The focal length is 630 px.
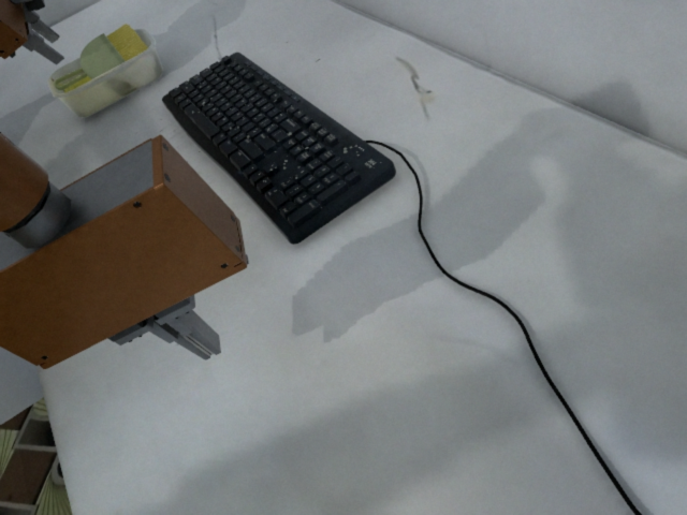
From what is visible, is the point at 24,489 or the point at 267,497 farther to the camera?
the point at 24,489

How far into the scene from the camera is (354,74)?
2.817 ft

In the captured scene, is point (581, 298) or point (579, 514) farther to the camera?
point (581, 298)

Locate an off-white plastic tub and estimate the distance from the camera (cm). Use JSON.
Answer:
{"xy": [129, 78], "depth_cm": 100.8}

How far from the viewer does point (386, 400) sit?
0.496 metres

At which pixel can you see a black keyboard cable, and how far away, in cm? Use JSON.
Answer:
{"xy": [522, 326], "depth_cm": 49.8}

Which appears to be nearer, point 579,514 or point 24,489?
point 579,514

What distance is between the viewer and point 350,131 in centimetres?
73.4

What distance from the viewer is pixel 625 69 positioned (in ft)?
1.914

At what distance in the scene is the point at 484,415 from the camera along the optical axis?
18.23 inches

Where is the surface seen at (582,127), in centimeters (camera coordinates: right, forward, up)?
(24.5, 64.7, 13.4)

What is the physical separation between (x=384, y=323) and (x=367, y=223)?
0.435ft

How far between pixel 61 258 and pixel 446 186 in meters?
0.406

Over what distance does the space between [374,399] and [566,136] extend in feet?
1.125

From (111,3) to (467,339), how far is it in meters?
1.236

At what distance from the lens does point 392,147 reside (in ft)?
2.271

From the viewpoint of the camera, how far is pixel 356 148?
0.707 metres

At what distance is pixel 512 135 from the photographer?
67.1 centimetres

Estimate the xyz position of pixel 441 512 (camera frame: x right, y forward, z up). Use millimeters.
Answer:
(66, 425, -171)
